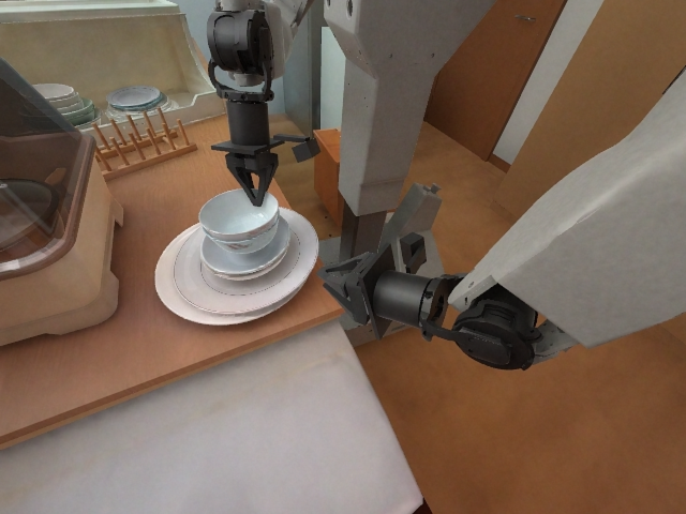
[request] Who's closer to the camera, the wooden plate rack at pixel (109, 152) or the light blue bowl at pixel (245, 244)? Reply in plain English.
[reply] Going with the light blue bowl.
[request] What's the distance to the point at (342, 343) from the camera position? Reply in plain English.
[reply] 0.474 meters from the camera.
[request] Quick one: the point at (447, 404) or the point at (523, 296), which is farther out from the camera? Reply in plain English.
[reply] The point at (447, 404).
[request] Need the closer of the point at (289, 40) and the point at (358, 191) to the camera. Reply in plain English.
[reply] Should be the point at (289, 40).
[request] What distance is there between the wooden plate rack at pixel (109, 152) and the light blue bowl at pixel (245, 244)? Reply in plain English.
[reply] 0.613 meters or so.
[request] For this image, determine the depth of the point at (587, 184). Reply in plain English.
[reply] 0.187 meters.
